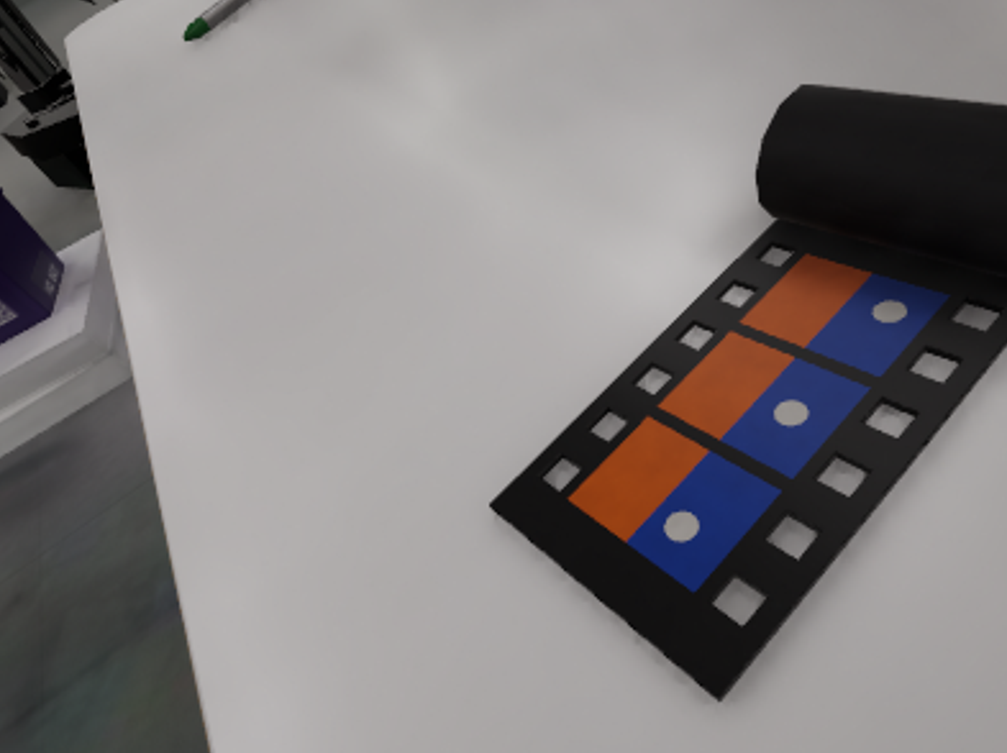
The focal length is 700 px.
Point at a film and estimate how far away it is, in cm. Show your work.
Position in the image: (716, 464)
Edges: (596, 596), (992, 102)
Apparent size = sqrt((992 - 596)^2 + (596 - 102)^2) = 633 px
Physical size ≈ 9.4 cm
Distance = focal length * physical size / apparent size = 700 * 9.4 / 633 = 10.4 cm
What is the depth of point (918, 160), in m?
0.106
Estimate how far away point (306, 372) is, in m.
0.165
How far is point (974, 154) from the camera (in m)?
0.101
